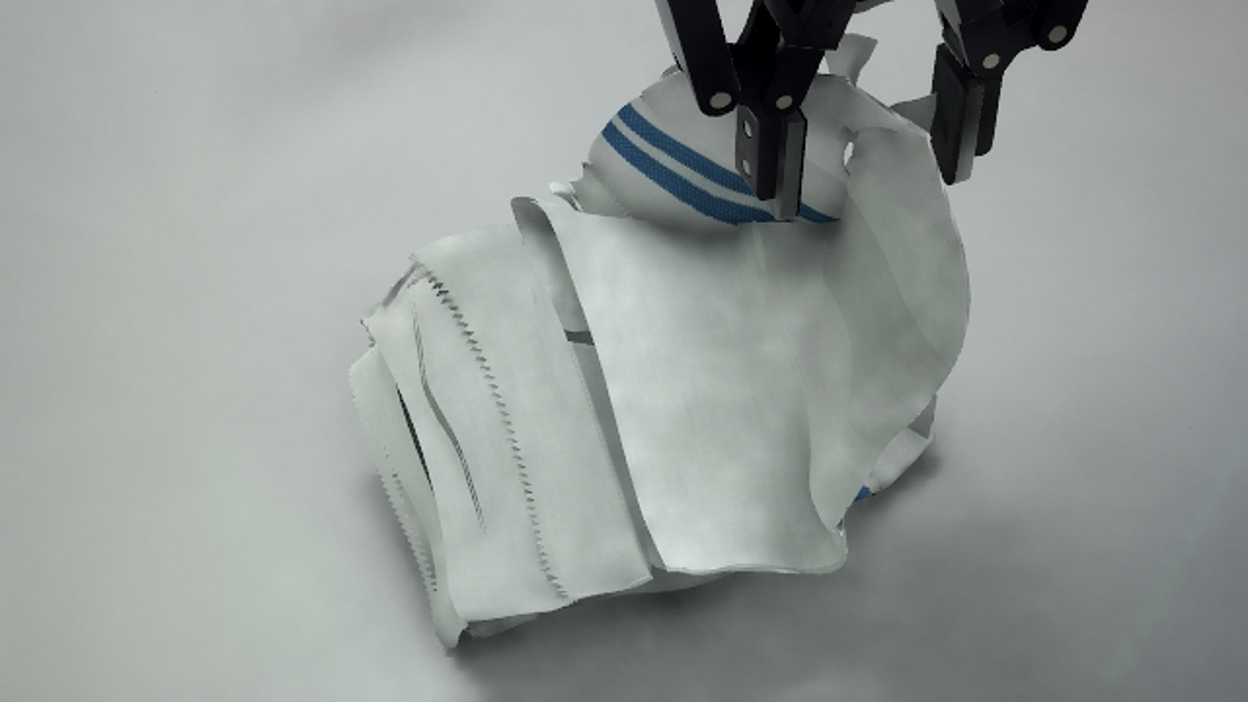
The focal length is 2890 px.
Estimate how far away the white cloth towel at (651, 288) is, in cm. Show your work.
True span ≈ 14.3 cm
Edge pixels: (617, 113), (710, 580)
Span in the image = √((710 − 617)² + (580 − 113)²) = 476 px
Depth = focal length × true span ÷ span in the image = 2890 × 14.3 ÷ 476 = 86.8 cm
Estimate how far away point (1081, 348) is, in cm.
96.8
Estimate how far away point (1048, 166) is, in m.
1.035
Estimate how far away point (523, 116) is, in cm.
104.8
